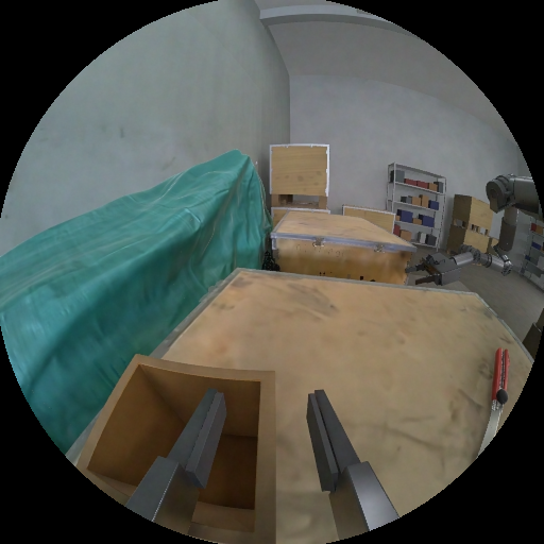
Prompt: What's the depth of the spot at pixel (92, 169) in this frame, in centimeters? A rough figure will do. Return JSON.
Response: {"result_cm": 40}

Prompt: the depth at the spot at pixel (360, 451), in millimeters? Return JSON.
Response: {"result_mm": 97}

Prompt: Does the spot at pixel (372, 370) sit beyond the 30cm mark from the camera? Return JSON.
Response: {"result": false}

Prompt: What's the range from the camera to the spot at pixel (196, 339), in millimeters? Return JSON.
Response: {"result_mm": 230}

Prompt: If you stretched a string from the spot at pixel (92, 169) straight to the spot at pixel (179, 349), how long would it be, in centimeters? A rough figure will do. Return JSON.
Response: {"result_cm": 73}

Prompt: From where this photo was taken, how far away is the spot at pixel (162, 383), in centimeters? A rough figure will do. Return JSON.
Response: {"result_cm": 8}

